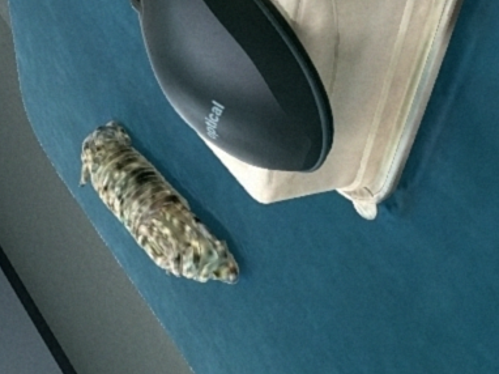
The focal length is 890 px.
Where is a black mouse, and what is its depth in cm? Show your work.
Position in the image: (233, 73)
Opposite edges: (163, 91), (276, 6)
Span in pixels = √((276 − 163)² + (91 − 6)²) = 141 px
True span ≈ 5.1 cm
Depth = focal length × true span / span in pixels = 890 × 5.1 / 141 = 32.2 cm
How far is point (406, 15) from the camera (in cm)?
31.2
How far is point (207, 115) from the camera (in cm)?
30.7
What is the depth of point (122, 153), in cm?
66.0
